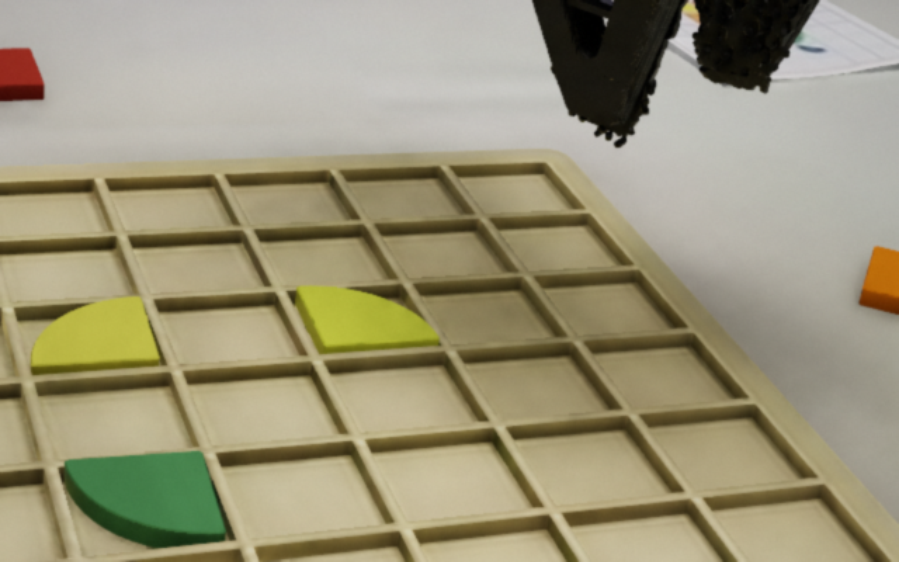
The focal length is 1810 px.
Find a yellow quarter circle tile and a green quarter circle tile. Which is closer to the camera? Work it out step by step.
Yellow quarter circle tile: pixel (340, 329), depth: about 38.9 cm
Green quarter circle tile: pixel (180, 516), depth: about 32.4 cm
Comparison: 32.4 < 38.9
Answer: green quarter circle tile
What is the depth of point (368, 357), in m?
0.38
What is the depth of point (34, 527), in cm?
32.5
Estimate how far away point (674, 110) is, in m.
0.54
